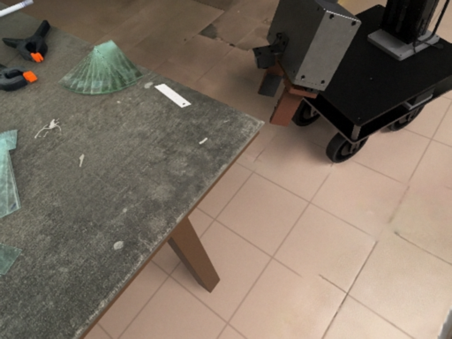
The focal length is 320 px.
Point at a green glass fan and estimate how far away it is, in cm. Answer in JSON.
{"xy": [102, 79], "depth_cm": 67.5}
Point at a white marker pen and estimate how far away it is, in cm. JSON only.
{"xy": [19, 5], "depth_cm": 92.8}
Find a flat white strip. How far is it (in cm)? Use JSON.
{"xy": [171, 93], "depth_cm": 63.8}
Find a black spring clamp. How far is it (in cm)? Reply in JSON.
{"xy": [37, 52], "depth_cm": 75.5}
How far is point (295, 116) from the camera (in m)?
1.410
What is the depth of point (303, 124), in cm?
148.3
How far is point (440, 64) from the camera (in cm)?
110.9
